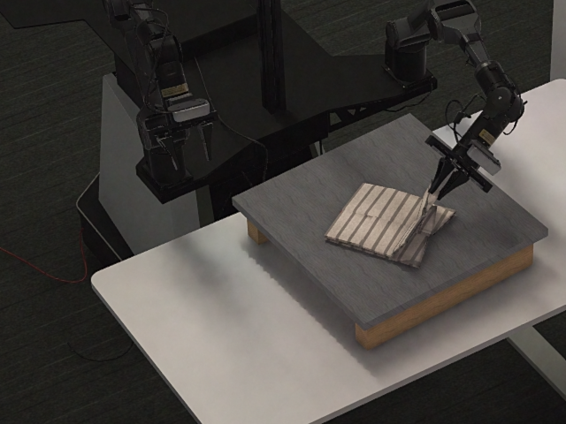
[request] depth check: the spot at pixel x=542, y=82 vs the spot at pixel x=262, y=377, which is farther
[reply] the spot at pixel x=542, y=82
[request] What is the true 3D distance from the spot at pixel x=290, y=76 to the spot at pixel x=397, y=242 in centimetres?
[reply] 69 cm
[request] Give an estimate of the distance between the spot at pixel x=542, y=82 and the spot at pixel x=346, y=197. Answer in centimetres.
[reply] 173 cm
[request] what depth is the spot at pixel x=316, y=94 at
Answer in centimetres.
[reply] 493 cm
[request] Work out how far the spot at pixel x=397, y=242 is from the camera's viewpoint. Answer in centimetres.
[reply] 444 cm
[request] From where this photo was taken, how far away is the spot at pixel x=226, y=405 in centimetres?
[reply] 429 cm
